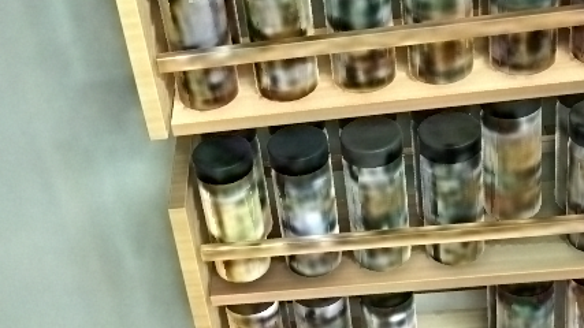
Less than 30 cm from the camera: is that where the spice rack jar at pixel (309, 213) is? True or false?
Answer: False
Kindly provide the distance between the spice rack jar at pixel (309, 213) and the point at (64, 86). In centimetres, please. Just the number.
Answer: 20.2
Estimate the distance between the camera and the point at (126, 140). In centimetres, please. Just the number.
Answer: 88.5
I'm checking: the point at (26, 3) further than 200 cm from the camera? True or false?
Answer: False
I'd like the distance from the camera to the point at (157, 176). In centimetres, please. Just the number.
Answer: 90.7
